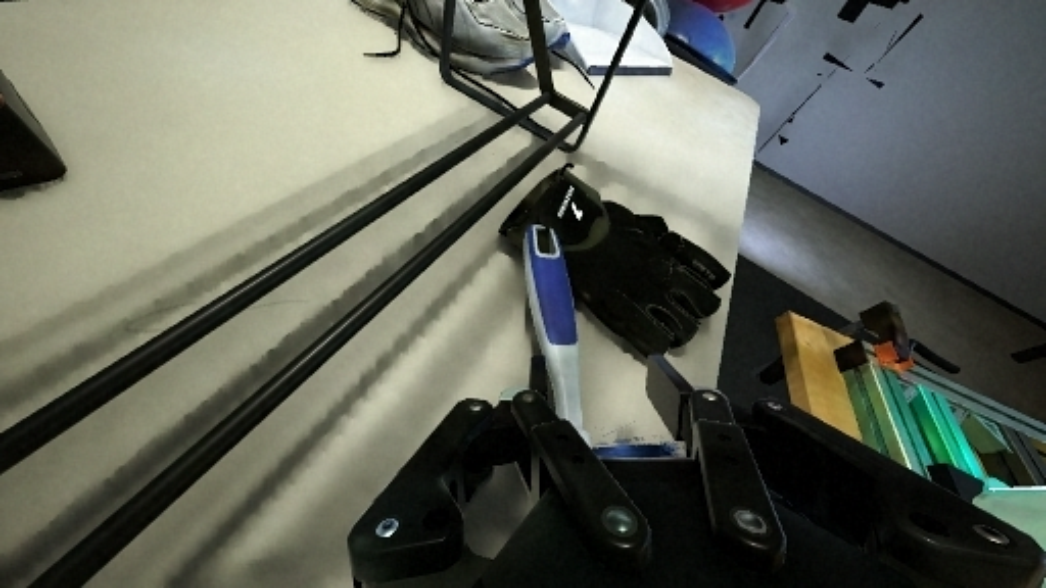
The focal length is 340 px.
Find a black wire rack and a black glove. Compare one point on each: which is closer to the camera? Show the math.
Black wire rack: at (229, 429), depth ≈ 11.1 cm
Black glove: at (609, 250), depth ≈ 25.3 cm
Compare the depths: 11.1 < 25.3
Answer: black wire rack
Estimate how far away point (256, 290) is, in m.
0.14
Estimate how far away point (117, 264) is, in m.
0.17
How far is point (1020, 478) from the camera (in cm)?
43.0
